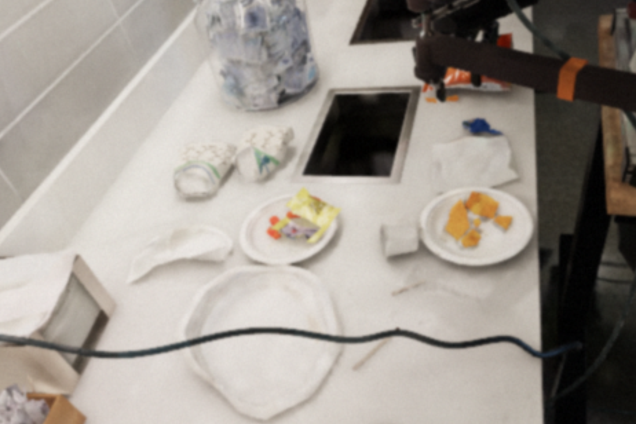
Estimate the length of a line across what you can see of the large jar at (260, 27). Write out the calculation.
Physical size ≈ 20.7 cm
Edge pixels: (201, 42), (308, 16)
Size in pixels = √((308 − 201)² + (42 − 16)²) = 110 px
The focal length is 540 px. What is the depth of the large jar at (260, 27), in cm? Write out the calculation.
Depth = focal length × physical size ÷ size in pixels = 540 × 20.7 ÷ 110 = 101.6 cm
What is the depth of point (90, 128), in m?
0.974
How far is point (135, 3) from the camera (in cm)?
108.0
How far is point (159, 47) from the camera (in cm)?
116.0
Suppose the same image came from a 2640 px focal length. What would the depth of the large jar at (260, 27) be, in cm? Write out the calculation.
Depth = focal length × physical size ÷ size in pixels = 2640 × 20.7 ÷ 110 = 496.8 cm
